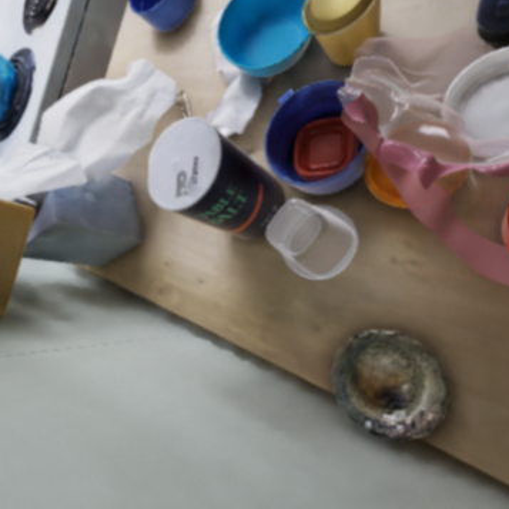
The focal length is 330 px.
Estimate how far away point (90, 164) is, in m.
0.42
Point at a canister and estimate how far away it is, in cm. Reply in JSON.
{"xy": [230, 196], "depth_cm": 29.7}
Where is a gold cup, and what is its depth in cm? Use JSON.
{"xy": [352, 42], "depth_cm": 32.9}
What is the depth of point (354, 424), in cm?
30.8
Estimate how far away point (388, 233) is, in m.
0.32
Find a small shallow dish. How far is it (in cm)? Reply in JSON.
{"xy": [392, 384], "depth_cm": 29.6}
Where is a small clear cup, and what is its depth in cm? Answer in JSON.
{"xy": [300, 224], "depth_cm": 29.2}
